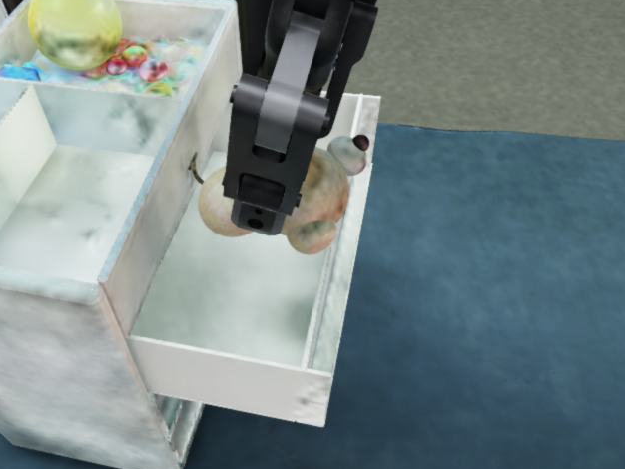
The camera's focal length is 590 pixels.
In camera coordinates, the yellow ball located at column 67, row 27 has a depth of 30.7 centimetres.
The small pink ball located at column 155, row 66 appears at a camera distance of 33.4 centimetres.
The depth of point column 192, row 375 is 28.9 centimetres.
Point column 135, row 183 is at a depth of 31.7 centimetres.
